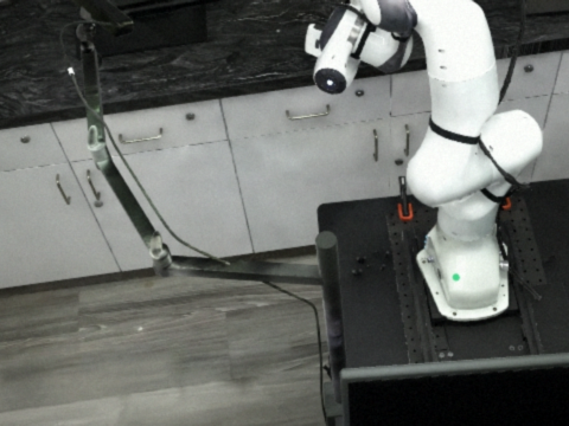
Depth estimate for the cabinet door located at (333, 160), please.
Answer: 2.34 m
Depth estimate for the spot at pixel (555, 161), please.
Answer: 2.46 m
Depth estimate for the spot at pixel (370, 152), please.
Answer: 2.33 m
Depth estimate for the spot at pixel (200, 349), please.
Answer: 2.63 m
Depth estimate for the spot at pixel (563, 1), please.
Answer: 2.03 m
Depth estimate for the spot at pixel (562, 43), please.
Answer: 2.06 m
